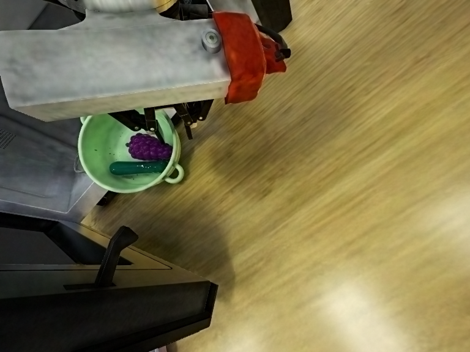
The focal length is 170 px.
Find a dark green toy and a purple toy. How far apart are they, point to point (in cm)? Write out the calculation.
Dark green toy: at (116, 170), depth ≈ 29.0 cm
Purple toy: at (147, 150), depth ≈ 27.8 cm
Gap in the image plane ≈ 6.9 cm
Depth gap = 29.0 − 27.8 = 1.2 cm
Distance = √(gap in the image plane² + depth gap²) = √(6.9² + 1.2²) = 7.0 cm
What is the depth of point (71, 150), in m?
0.507
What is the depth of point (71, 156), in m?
0.487
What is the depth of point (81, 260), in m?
0.177
